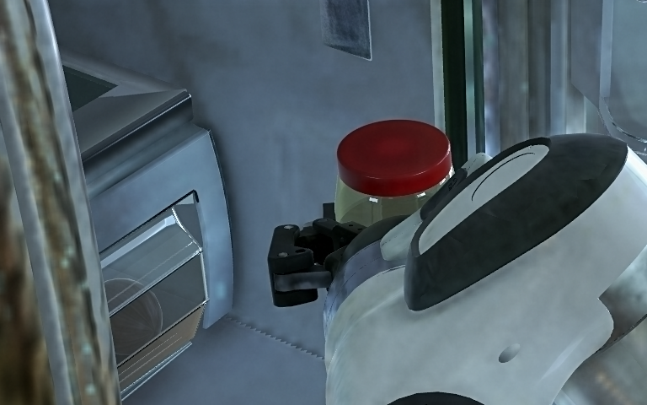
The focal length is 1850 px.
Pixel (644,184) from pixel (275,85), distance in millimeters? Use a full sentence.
The vector from pixel (644,184) to pixel (275,85) has a length of 562 mm.
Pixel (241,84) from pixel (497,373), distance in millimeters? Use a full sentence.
The vector from pixel (241,84) to pixel (497,373) has a length of 616 mm.
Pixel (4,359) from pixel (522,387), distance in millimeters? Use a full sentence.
The vector from pixel (4,359) to pixel (522,387) has a length of 216 mm.
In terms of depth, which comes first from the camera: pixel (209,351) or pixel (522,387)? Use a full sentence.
Between pixel (209,351) and pixel (522,387), the one more in the foreground is pixel (522,387).
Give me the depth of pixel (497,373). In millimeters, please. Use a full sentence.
The distance from the camera to pixel (497,373) comes out to 713 mm.
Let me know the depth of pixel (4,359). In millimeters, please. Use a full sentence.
Looking through the camera, pixel (4,359) is about 768 mm away.
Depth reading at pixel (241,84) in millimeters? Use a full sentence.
Pixel (241,84) lies at roughly 1298 mm from the camera.
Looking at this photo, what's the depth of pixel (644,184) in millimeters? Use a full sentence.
The distance between the lens and pixel (644,184) is 742 mm.
